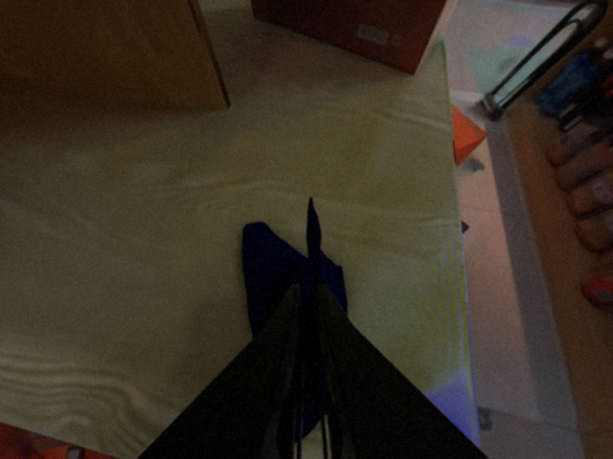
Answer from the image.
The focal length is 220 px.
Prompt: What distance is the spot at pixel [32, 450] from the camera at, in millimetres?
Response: 418

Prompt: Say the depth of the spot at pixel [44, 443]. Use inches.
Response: 18.8

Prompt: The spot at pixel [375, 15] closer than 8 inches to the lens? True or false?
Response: False

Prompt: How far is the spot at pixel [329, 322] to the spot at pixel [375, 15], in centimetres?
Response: 41.2

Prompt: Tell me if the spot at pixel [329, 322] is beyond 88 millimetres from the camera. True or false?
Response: False

